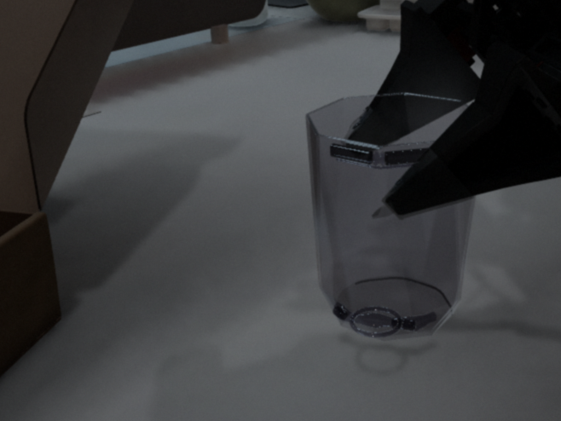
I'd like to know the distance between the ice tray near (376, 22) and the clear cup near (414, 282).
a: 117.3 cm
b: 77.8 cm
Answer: b
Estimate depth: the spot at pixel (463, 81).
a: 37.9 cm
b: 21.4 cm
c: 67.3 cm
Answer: a
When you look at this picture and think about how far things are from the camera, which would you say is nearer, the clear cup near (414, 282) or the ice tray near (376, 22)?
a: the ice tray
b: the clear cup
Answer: b
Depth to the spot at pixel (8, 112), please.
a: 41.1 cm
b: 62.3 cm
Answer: a
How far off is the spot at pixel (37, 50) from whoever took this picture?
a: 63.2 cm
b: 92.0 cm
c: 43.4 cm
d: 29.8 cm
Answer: c
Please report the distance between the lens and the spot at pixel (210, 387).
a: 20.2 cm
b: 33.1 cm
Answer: b
